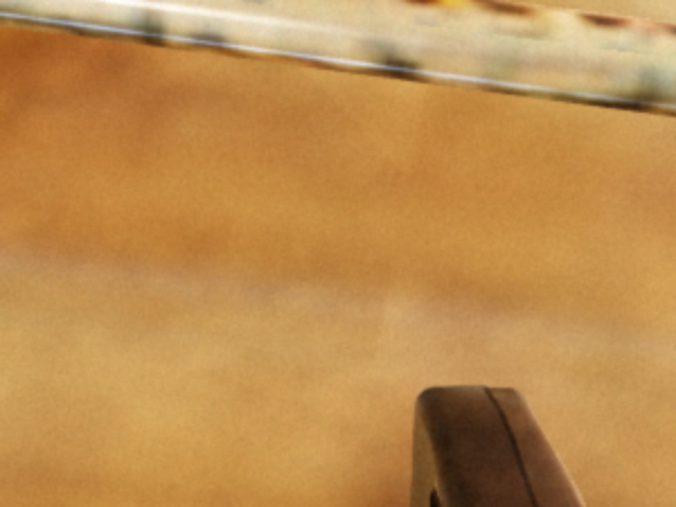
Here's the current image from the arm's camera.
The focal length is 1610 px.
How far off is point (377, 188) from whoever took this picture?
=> 22.7 centimeters
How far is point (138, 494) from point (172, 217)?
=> 5.1 centimeters
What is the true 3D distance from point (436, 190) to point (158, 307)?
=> 4.6 centimeters
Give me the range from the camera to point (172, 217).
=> 21.9 centimeters
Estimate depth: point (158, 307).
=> 20.4 centimeters
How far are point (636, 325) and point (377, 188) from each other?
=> 4.2 centimeters
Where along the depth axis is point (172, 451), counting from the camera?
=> 18.4 centimeters
